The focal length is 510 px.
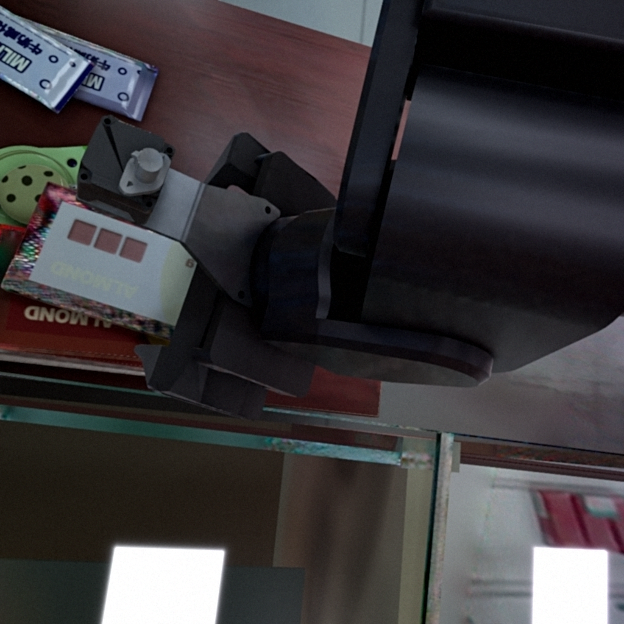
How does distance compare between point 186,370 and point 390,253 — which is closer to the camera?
point 390,253

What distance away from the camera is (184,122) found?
48.7 cm

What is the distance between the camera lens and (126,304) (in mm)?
300

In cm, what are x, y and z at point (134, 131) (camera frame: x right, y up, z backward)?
(-5.8, 6.0, -17.0)

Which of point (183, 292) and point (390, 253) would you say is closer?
point (390, 253)

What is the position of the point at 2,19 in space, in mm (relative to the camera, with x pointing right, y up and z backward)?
(-266, 251, -442)

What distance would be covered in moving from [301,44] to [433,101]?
1.602 ft

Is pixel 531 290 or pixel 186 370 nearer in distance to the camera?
pixel 531 290

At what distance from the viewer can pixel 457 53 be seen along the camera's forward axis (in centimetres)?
12.0

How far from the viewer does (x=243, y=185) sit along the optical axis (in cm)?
26.8

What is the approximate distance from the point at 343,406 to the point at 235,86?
329 millimetres

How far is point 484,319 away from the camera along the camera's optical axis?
0.452 feet

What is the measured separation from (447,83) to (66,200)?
25.7cm

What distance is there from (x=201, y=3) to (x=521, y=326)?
51.9 cm

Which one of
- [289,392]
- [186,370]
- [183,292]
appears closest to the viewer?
[186,370]

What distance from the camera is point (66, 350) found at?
297mm

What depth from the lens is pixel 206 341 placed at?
0.212 m

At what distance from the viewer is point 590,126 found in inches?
4.26

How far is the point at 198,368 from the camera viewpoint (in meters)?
0.222

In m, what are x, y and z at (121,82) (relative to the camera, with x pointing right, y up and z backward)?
(-0.174, 0.209, -0.469)

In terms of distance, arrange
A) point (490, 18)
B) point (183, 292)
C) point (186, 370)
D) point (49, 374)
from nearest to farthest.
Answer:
point (490, 18) < point (186, 370) < point (183, 292) < point (49, 374)

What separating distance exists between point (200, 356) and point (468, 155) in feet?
0.462

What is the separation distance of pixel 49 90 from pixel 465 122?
1.468 feet
